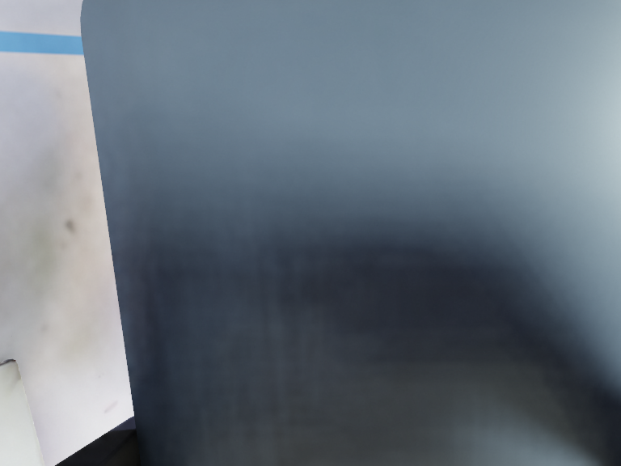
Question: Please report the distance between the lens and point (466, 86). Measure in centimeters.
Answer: 8.1 cm.

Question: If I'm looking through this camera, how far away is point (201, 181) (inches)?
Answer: 3.5 in.

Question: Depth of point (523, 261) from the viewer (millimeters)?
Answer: 89 mm.

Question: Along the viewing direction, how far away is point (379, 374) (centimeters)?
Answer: 9.7 cm.

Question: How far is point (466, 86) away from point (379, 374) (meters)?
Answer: 0.038 m.

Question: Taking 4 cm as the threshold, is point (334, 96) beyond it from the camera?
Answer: Yes.

